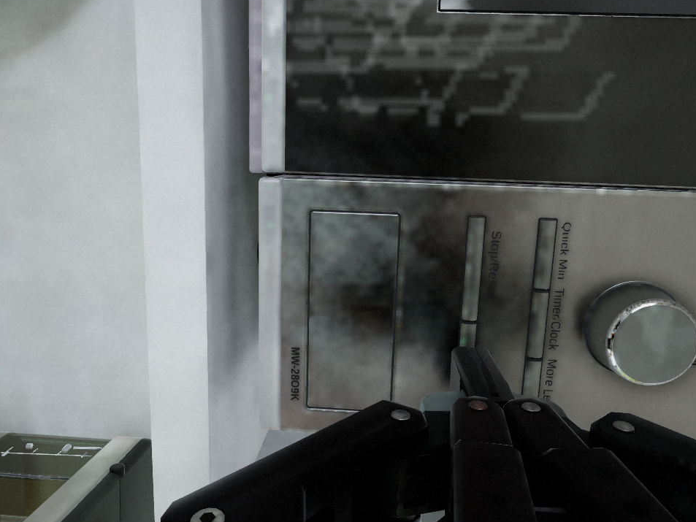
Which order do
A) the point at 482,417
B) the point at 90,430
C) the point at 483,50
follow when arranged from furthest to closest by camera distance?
the point at 90,430 > the point at 483,50 > the point at 482,417

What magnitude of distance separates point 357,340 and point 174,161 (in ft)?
0.260

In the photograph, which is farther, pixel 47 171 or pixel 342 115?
pixel 47 171

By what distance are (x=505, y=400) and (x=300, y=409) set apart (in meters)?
0.077

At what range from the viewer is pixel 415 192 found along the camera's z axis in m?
0.163

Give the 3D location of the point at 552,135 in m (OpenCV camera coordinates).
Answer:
(0.061, -0.038, 0.159)

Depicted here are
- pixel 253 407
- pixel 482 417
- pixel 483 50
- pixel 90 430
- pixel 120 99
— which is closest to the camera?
pixel 482 417

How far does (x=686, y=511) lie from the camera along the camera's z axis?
0.354 ft

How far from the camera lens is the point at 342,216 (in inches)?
6.55

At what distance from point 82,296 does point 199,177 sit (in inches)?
18.79

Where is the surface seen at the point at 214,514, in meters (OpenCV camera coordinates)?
(-0.021, 0.039, 0.082)

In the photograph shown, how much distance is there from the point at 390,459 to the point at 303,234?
0.262 ft

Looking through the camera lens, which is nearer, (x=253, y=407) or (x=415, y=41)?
(x=415, y=41)

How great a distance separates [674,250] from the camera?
16.2cm

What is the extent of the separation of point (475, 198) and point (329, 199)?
4.5 centimetres

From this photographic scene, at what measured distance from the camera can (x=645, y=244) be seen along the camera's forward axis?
6.38 inches

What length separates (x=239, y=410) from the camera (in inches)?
8.09

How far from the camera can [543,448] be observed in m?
0.103

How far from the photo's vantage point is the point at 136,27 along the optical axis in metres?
0.146

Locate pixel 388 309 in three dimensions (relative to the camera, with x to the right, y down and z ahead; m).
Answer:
(0.013, 0.016, 0.171)

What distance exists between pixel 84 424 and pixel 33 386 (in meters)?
0.069

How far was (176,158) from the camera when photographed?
15.2 centimetres

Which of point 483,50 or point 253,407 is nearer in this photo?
point 483,50
